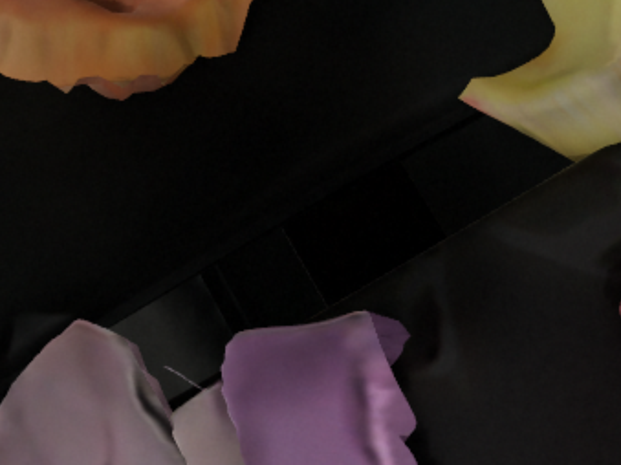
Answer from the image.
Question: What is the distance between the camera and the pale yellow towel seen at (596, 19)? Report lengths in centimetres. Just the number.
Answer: 24.3

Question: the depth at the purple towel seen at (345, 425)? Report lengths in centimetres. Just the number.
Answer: 19.7

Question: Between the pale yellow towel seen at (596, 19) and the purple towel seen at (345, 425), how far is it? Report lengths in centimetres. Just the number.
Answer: 20.6

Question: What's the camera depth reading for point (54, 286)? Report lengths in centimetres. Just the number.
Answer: 25.2

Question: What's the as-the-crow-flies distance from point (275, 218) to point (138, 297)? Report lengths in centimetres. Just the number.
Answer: 7.1

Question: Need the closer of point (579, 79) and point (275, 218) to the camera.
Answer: point (579, 79)

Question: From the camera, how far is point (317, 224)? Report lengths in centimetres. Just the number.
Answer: 34.6

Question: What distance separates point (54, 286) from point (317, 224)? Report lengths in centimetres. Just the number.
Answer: 15.3

